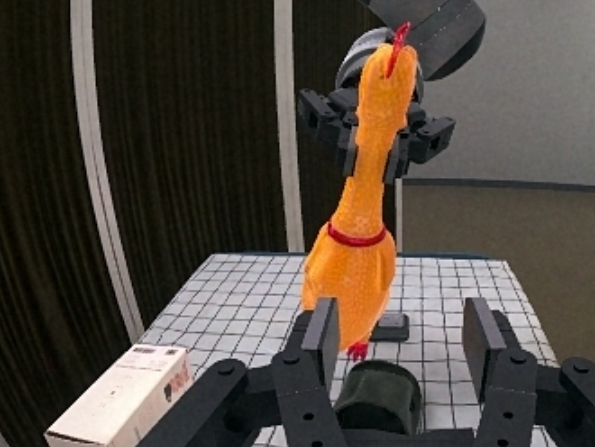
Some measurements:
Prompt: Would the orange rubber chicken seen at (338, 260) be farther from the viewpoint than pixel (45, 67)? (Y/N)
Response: N

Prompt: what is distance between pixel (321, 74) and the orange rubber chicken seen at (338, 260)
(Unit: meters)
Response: 0.937 metres

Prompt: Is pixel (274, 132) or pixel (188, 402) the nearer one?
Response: Pixel (188, 402)

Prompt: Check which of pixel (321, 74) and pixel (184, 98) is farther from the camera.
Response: Pixel (321, 74)

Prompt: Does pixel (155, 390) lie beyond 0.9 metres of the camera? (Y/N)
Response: N

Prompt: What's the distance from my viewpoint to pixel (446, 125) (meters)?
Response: 0.315 metres

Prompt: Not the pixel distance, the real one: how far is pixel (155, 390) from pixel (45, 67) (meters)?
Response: 0.713 metres

